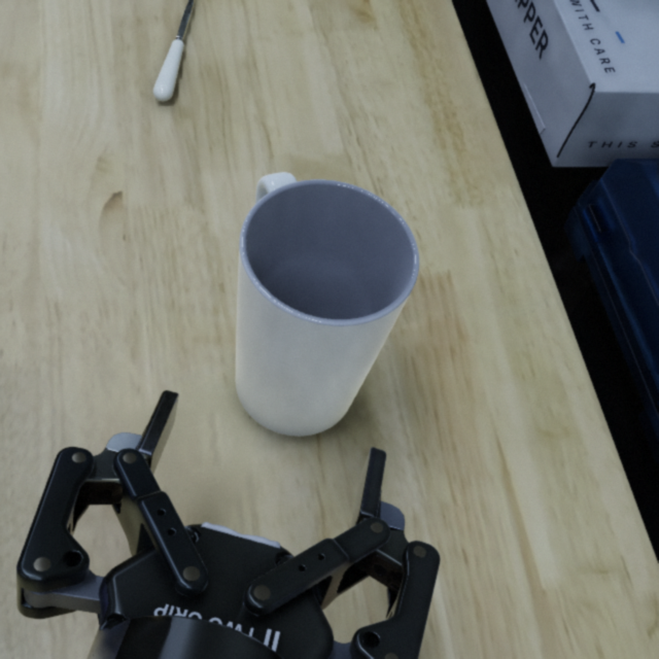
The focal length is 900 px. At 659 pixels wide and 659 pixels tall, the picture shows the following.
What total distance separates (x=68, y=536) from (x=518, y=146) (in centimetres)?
106.2

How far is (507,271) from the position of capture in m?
0.593

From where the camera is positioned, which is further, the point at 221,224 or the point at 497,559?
the point at 221,224

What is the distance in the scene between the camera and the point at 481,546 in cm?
48.4

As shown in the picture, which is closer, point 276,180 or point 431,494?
point 276,180

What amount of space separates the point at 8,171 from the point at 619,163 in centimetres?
68.7

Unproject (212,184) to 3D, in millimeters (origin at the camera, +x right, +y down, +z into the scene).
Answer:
(-77, -95, 592)

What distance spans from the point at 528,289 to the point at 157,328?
239 millimetres

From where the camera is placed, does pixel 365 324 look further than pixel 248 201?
No

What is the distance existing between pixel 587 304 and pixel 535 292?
538 mm

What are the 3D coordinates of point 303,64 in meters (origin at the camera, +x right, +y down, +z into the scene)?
(-0.019, -0.197, 0.670)

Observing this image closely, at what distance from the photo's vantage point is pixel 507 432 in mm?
525

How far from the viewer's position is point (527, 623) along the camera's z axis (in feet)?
1.526

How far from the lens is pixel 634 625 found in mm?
474

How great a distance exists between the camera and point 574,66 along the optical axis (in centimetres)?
96.2

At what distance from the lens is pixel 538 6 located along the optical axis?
1.034 metres

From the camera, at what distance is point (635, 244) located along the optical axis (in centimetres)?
94.0
